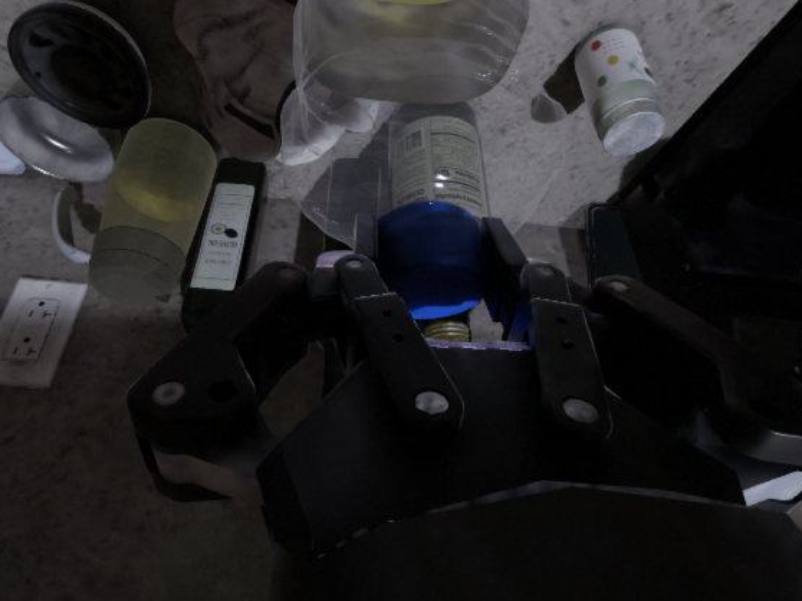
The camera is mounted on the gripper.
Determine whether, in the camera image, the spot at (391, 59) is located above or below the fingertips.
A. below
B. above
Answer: B
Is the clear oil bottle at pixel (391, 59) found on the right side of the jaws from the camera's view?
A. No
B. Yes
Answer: A
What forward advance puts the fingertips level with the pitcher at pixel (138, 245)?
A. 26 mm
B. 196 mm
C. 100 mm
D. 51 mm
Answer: B
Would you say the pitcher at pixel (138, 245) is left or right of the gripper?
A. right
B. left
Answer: B
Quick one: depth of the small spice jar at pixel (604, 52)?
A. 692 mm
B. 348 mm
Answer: B
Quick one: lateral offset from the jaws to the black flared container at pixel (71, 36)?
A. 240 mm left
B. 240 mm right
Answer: A
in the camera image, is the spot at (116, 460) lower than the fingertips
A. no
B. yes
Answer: B
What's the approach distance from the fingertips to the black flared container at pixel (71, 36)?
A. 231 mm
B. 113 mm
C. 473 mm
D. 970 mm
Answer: A
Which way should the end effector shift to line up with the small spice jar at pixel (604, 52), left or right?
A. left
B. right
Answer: B
